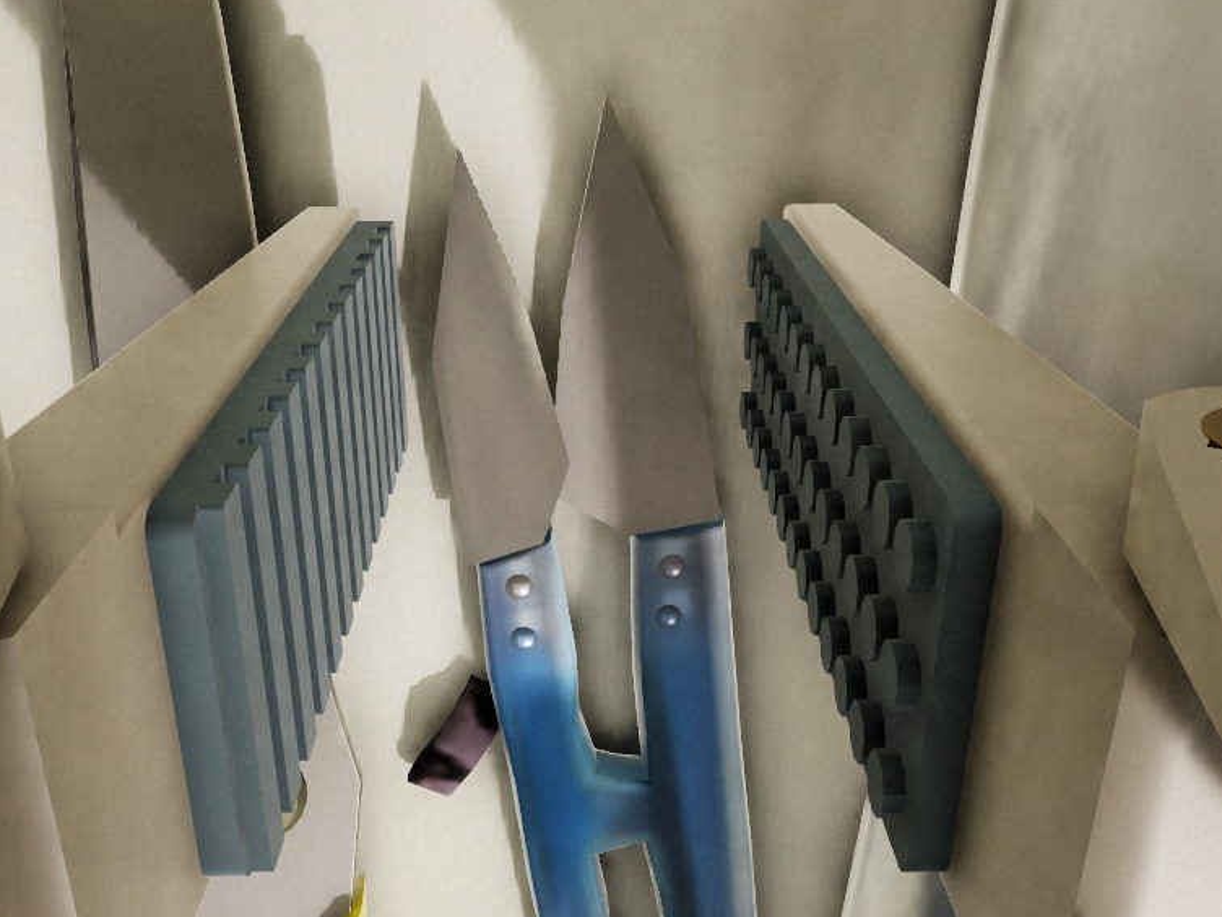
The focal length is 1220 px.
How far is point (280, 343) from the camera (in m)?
0.068
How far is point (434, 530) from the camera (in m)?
0.117
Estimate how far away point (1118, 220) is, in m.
0.088
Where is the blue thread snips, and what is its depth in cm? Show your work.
Position in the image: (563, 786)
Endpoints: (479, 584), (726, 543)
Size in pixels = √((726 - 479)² + (584 - 543)²) = 250 px
Physical size ≈ 2.3 cm
Distance from the camera = focal length · physical size / size in pixels = 1220 · 2.3 / 250 = 11.2 cm
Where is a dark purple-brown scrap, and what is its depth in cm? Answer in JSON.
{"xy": [468, 716], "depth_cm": 12.1}
